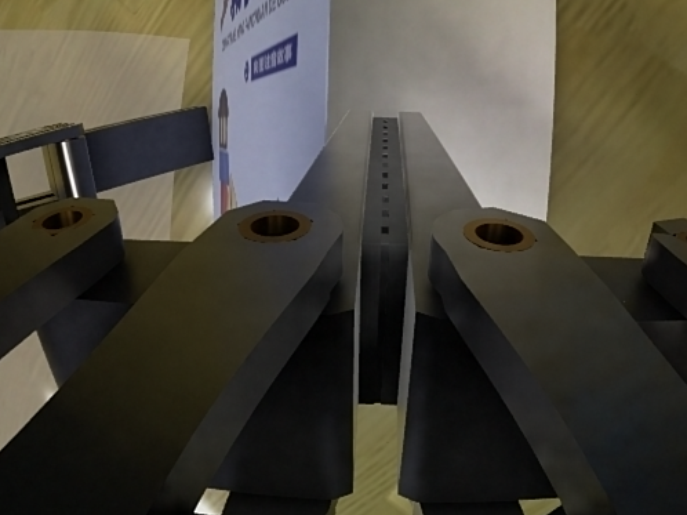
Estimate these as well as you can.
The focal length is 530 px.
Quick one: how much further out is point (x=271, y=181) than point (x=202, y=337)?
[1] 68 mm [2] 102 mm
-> [2]
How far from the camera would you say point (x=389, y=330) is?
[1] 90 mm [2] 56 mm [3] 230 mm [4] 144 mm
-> [2]
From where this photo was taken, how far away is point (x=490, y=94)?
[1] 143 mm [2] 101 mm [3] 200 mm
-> [3]
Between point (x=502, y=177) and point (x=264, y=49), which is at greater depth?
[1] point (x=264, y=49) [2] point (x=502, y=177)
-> [2]
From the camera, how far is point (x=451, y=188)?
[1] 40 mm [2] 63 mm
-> [2]
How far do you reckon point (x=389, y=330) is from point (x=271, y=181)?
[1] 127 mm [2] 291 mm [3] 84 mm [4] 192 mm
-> [3]
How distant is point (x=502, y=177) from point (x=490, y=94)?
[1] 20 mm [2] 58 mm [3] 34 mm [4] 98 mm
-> [3]
